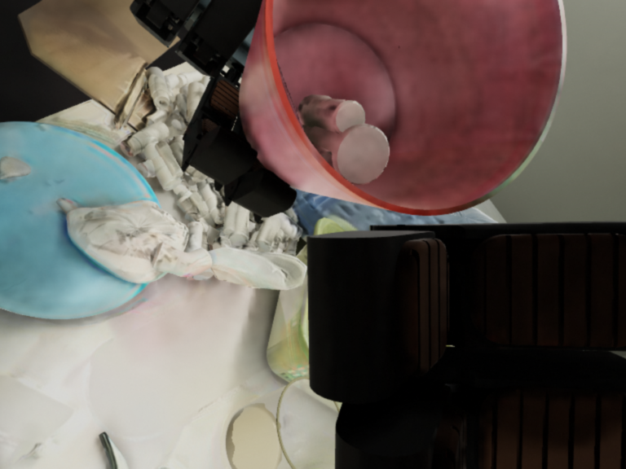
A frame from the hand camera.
**Tell me the distance from the viewpoint to the point at <257, 269>. Measure in m.**
roughly 0.372 m

**Depth estimate for the blue round disc at <1, 226>, please. Measure in m.**
roughly 0.271 m

**What is the depth value of the point at <535, 291>? Measure in m.**
roughly 0.062 m

**How far from the camera would you say the cardboard strip at <142, 76> is? Measure in m.**
roughly 0.494 m

**How far is the point at <382, 440> from me, looking through this camera? Measure in m.**
roughly 0.044 m

**What depth would a depth sensor at the camera report for the point at <572, 347>? Measure in m.**
roughly 0.063 m

**Need to know the nearer one: the point at <368, 43> or the point at <100, 326>.**
the point at <368, 43>

